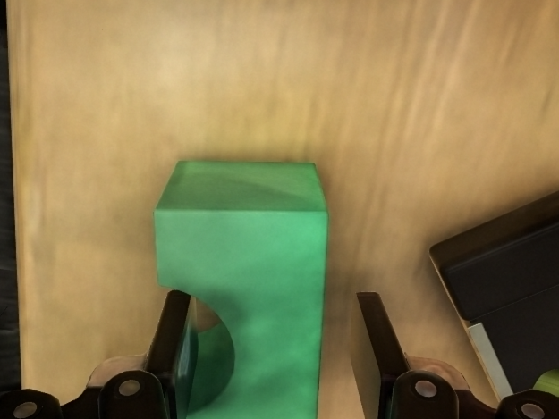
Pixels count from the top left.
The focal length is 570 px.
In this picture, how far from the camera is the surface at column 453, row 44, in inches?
5.7 in

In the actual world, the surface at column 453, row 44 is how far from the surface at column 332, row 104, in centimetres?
3.3 cm

